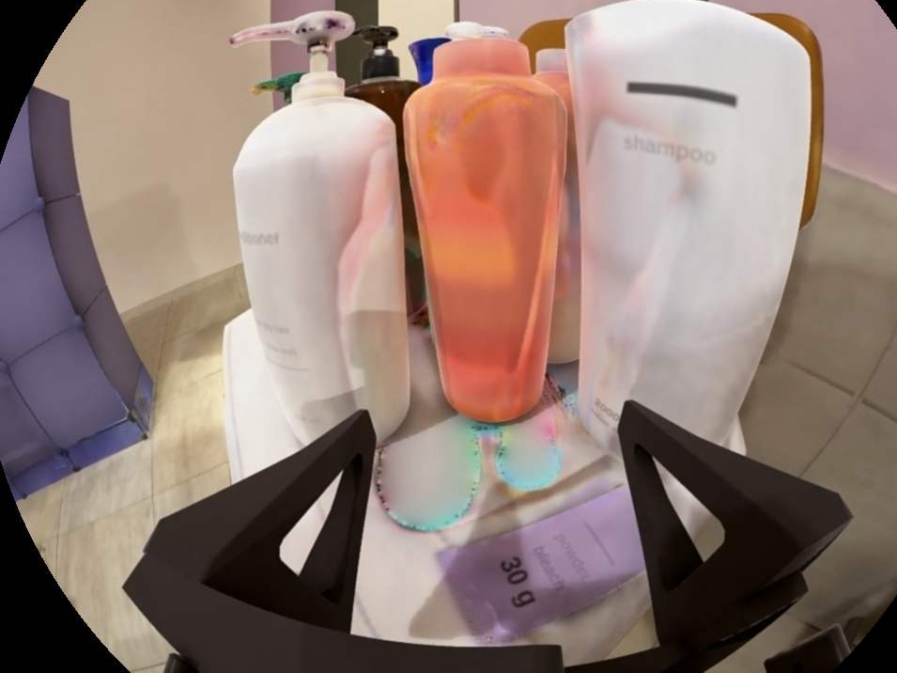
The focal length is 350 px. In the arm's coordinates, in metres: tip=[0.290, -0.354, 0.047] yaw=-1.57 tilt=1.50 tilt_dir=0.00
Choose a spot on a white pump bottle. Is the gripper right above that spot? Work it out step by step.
White pump bottle: pixel (329, 215)
Going straight down, the gripper lands at: (494, 530)
Offset right in the picture ≈ -0.065 m
Offset up in the picture ≈ 0.053 m
Picture right, in the arm's axes = (cos(yaw), sin(yaw)) = (cos(-1.57), sin(-1.57)) = (0.001, -1.000)
Picture up, in the arm's axes = (-sin(yaw), cos(yaw)) = (1.000, 0.001)
Move = offset right · picture right + offset up · picture up = -0.065 · (0.001, -1.000) + 0.053 · (1.000, 0.001) = (0.053, 0.065) m
Target = tip + move = (0.290, -0.354) + (0.053, 0.065) = (0.343, -0.289) m
Distance to move = √(0.053² + 0.065²) = 0.084 m
Lined up (within 0.02 m)? 0.084 ≥ 0.02, so no
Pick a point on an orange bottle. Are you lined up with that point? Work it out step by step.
Orange bottle: pixel (498, 231)
Going straight down, the gripper lands at: (494, 530)
Offset right in the picture ≈ 0.003 m
Offset up in the picture ≈ 0.068 m
Picture right, in the arm's axes = (cos(yaw), sin(yaw)) = (cos(-1.57), sin(-1.57)) = (0.001, -1.000)
Picture up, in the arm's axes = (-sin(yaw), cos(yaw)) = (1.000, 0.001)
Move = offset right · picture right + offset up · picture up = 0.003 · (0.001, -1.000) + 0.068 · (1.000, 0.001) = (0.068, -0.003) m
Target = tip + move = (0.290, -0.354) + (0.068, -0.003) = (0.358, -0.357) m
Distance to move = √(0.068² + (-0.003)²) = 0.068 m
Lined up (within 0.02 m)? 0.068 ≥ 0.02, so no
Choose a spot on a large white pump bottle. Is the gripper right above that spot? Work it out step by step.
Large white pump bottle: pixel (668, 302)
Going straight down, the gripper lands at: (494, 530)
Offset right in the picture ≈ 0.068 m
Offset up in the picture ≈ 0.030 m
Picture right, in the arm's axes = (cos(yaw), sin(yaw)) = (cos(-1.57), sin(-1.57)) = (0.001, -1.000)
Picture up, in the arm's axes = (-sin(yaw), cos(yaw)) = (1.000, 0.001)
Move = offset right · picture right + offset up · picture up = 0.068 · (0.001, -1.000) + 0.030 · (1.000, 0.001) = (0.030, -0.068) m
Target = tip + move = (0.290, -0.354) + (0.030, -0.068) = (0.320, -0.422) m
Distance to move = √(0.030² + (-0.068)²) = 0.074 m
Lined up (within 0.02 m)? 0.074 ≥ 0.02, so no
